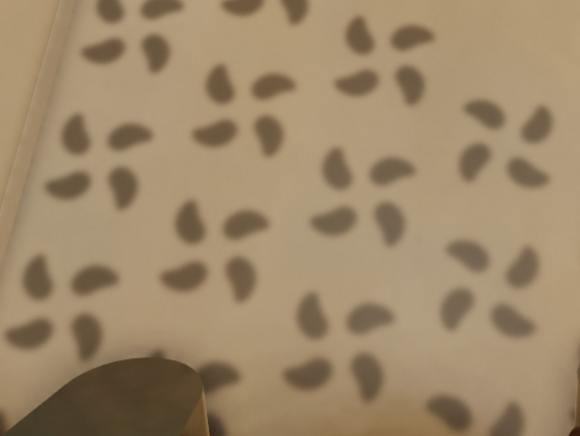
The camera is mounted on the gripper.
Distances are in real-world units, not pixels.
> How far are the spot at (x=568, y=226) and the spot at (x=164, y=415) from each other? A rough figure will do. Spell it out.
eight centimetres
> Give me the range from the camera to the spot at (x=386, y=222). A rough figure will do. Spell it out.
sixteen centimetres
> Can you measure the spot at (x=576, y=186) to the spot at (x=42, y=89)? A rough figure will do. Spell it out.
ten centimetres
> Straight-line distance, the spot at (x=466, y=112) to the spot at (x=234, y=26)? A rough figure will do. Spell it out.
five centimetres
> Check which of the spot at (x=466, y=112) and the spot at (x=164, y=415) is farther from the camera.
the spot at (x=466, y=112)
